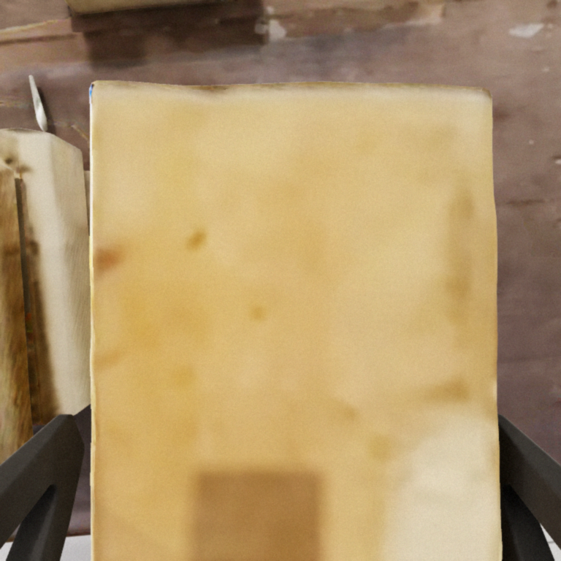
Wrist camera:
viewer distance to the point at (402, 408):
97 millimeters.
the point at (450, 99) ↔ the point at (402, 408) distance:
61 millimeters.
the thin off-white stick at (37, 105) distance to camera:
274 millimeters.
viewer distance to the point at (450, 99):
95 millimeters.
